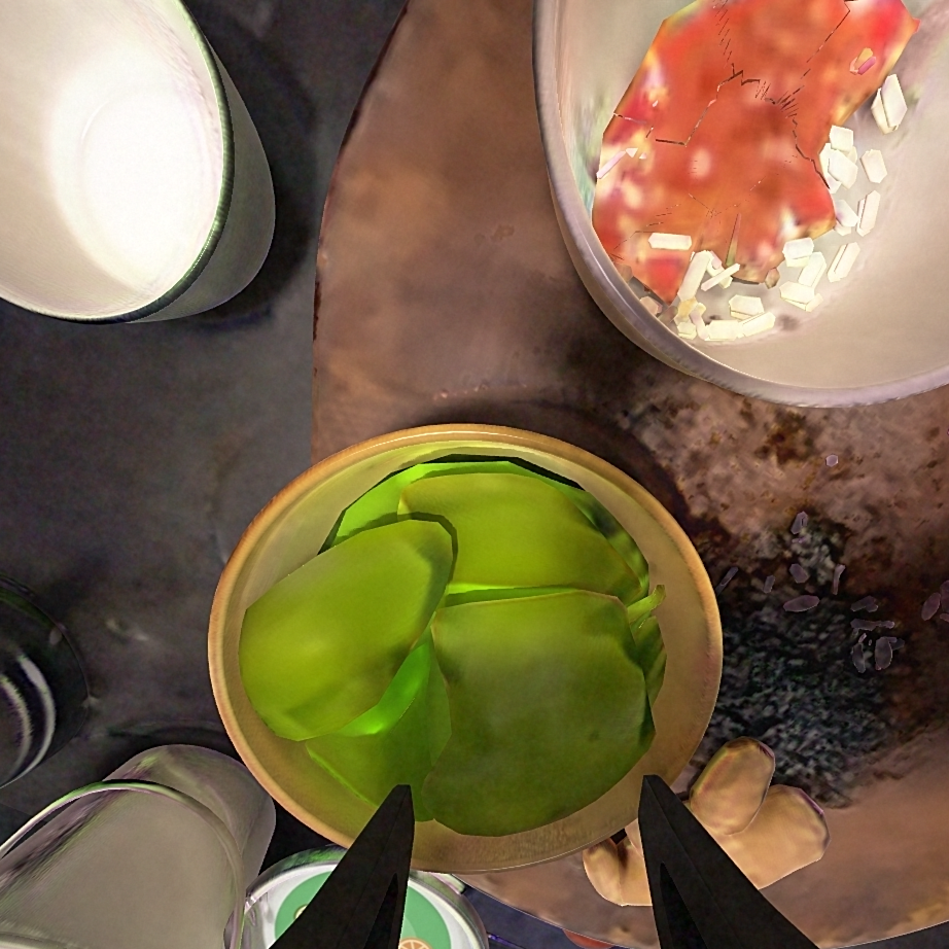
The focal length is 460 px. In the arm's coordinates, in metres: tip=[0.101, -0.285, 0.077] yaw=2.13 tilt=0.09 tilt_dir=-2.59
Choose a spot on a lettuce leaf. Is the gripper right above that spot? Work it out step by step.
Lettuce leaf: at (549, 733)
Spot straight below the gripper: (524, 759)
Gap right in the image ≈ 0.006 m
Gap up in the image ≈ 0.007 m
Image right, in the arm's axes = (cos(yaw), sin(yaw)) = (cos(2.13), sin(2.13)) = (-0.531, 0.848)
Image up, in the arm's axes = (-sin(yaw), cos(yaw)) = (-0.848, -0.531)
Move = gap right × image right + gap up × image up = 0.006 × (-0.531, 0.848) + 0.007 × (-0.848, -0.531) = (-0.009, 0.001) m
Goal = tip + move = (0.101, -0.285) + (-0.009, 0.001) = (0.092, -0.284) m
Length of the move = √((-0.009)² + 0.001²) = 0.009 m
Lined up (within 0.02 m)? 0.009 < 0.02, so yes
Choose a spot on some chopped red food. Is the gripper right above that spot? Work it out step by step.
Chopped red food: at (738, 136)
Spot straight below the gripper: (524, 759)
Gap right in the image ≈ 0.051 m
Gap up in the image ≈ 0.142 m
Image right, in the arm's axes = (cos(yaw), sin(yaw)) = (cos(2.13), sin(2.13)) = (-0.531, 0.848)
Image up, in the arm's axes = (-sin(yaw), cos(yaw)) = (-0.848, -0.531)
Move = gap right × image right + gap up × image up = 0.051 × (-0.531, 0.848) + 0.142 × (-0.848, -0.531) = (-0.147, -0.032) m
Goal = tip + move = (0.101, -0.285) + (-0.147, -0.032) = (-0.046, -0.317) m
Length of the move = √((-0.147)² + (-0.032)²) = 0.150 m
Lined up (within 0.02 m)? 0.150 ≥ 0.02, so no
